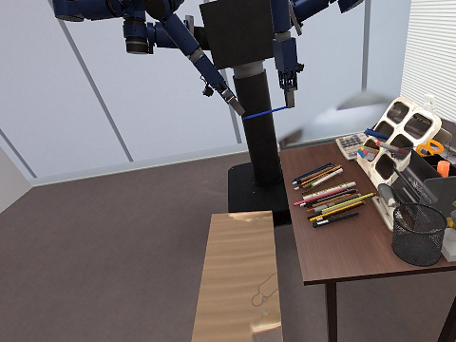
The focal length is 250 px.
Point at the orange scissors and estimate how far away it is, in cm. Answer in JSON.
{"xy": [432, 151], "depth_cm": 57.0}
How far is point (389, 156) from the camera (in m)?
0.70
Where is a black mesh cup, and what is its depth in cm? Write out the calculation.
Position in the image: (430, 259)
Edges: (410, 263), (423, 204)
Span in the image = √((423 − 410)² + (263 − 204)²) = 60 px
True span ≈ 12.6 cm
Depth = focal length × true span / span in the image = 250 × 12.6 / 60 = 52.5 cm
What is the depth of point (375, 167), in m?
0.74
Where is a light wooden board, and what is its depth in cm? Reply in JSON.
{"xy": [220, 315], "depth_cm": 79.1}
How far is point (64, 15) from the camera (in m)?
0.73
